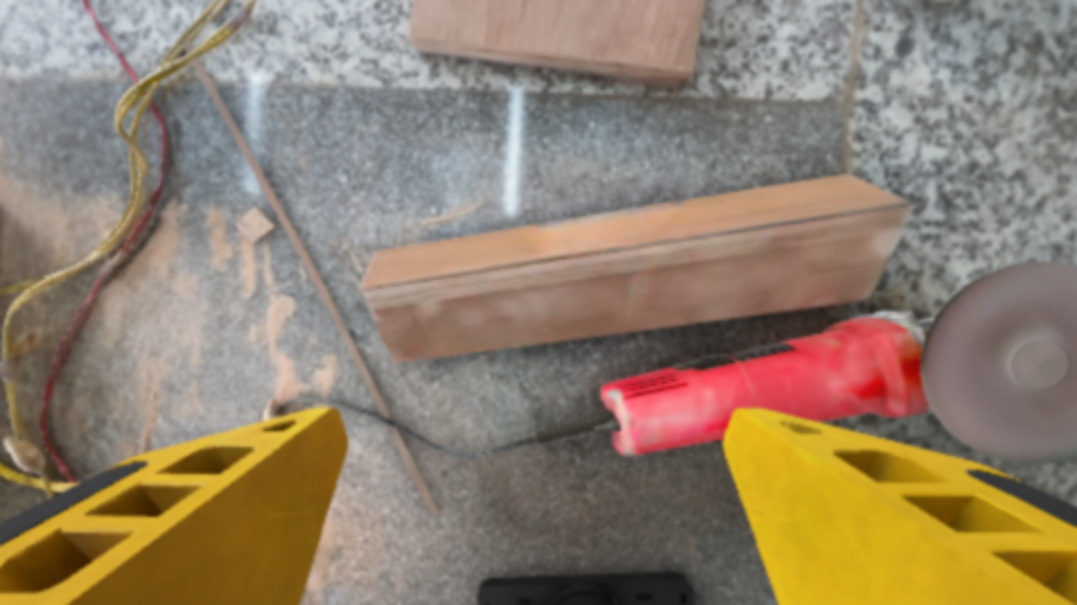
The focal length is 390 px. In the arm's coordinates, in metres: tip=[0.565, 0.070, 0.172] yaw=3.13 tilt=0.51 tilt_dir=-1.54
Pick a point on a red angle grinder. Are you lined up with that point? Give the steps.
Red angle grinder: pixel (996, 375)
Where the gripper would land: (532, 336)
Gap right in the image ≈ 0.296 m
Gap up in the image ≈ -0.022 m
Image right, in the arm's axes = (cos(yaw), sin(yaw)) = (cos(3.13), sin(3.13)) = (-1.000, 0.012)
Image up, in the arm's axes = (-sin(yaw), cos(yaw)) = (-0.012, -1.000)
Move = gap right × image right + gap up × image up = 0.296 × (-1.000, 0.012) + (-0.022) × (-0.012, -1.000) = (-0.296, 0.026) m
Goal = tip + move = (0.565, 0.070) + (-0.296, 0.026) = (0.269, 0.096) m
Distance to move = √((-0.296)² + 0.026²) = 0.297 m
Lined up (within 0.02 m)? 0.297 ≥ 0.02, so no
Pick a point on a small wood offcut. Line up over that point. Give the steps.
Small wood offcut: pixel (256, 231)
Where the gripper would land: (532, 336)
Gap right in the image ≈ -0.270 m
Gap up in the image ≈ 0.105 m
Image right, in the arm's axes = (cos(yaw), sin(yaw)) = (cos(3.13), sin(3.13)) = (-1.000, 0.012)
Image up, in the arm's axes = (-sin(yaw), cos(yaw)) = (-0.012, -1.000)
Move = gap right × image right + gap up × image up = -0.270 × (-1.000, 0.012) + 0.105 × (-0.012, -1.000) = (0.269, -0.108) m
Goal = tip + move = (0.565, 0.070) + (0.269, -0.108) = (0.834, -0.038) m
Distance to move = √(0.269² + (-0.108)²) = 0.290 m
Lined up already (within 0.02 m)? 0.290 ≥ 0.02, so no
